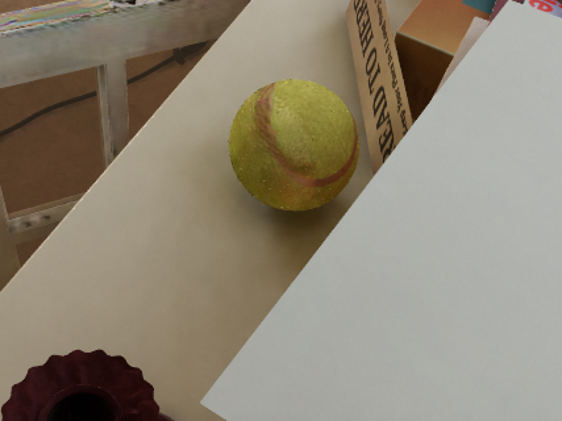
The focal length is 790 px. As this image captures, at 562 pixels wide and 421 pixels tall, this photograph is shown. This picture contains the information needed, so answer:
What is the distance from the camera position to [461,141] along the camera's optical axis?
0.266 meters

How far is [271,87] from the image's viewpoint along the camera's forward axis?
36.8cm

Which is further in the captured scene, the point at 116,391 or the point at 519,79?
the point at 519,79

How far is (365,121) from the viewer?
44.3 centimetres

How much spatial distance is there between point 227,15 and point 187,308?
0.425 metres

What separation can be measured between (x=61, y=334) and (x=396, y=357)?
7.12 inches

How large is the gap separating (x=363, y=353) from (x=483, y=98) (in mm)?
116

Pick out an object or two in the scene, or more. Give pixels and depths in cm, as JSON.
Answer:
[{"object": "yellow green tennis ball", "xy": [271, 159], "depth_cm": 35.5}]

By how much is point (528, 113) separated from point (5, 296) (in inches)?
9.15

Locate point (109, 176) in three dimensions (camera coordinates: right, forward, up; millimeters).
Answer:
(-87, 401, 17)

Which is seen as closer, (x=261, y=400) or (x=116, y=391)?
(x=261, y=400)

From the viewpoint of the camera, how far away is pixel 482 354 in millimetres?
215

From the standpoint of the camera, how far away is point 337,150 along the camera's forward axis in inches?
14.10

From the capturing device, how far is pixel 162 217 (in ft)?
1.270

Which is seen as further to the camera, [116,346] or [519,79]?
[116,346]

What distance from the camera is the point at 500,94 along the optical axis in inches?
11.16

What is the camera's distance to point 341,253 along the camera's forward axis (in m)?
0.232

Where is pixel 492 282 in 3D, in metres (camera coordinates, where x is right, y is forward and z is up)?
(0.062, 0.231, -0.021)
